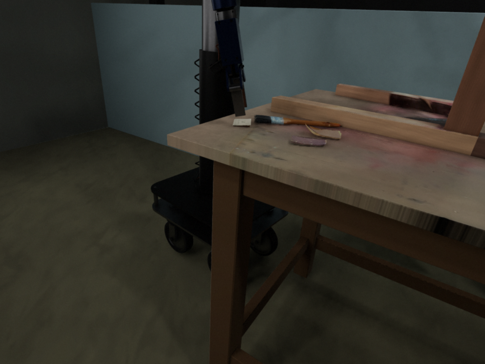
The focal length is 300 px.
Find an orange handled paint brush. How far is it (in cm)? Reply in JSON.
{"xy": [284, 121], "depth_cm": 70.8}
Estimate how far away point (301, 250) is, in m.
1.314
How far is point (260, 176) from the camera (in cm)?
58.1
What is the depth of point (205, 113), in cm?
121.7
